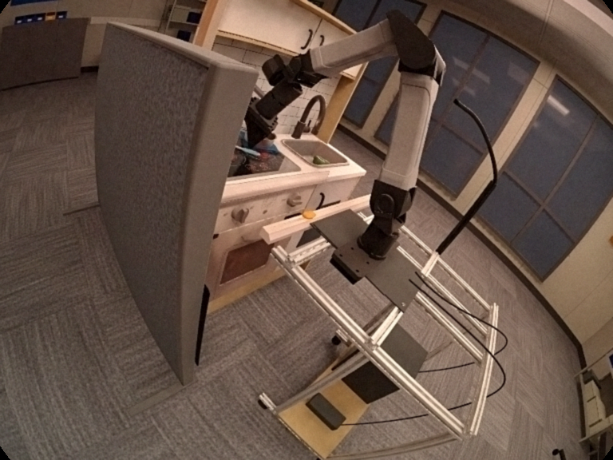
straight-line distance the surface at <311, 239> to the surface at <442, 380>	105.4 cm
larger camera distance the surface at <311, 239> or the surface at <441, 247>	The surface at <311, 239>
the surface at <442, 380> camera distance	109.4 cm
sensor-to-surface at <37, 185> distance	90.5 cm
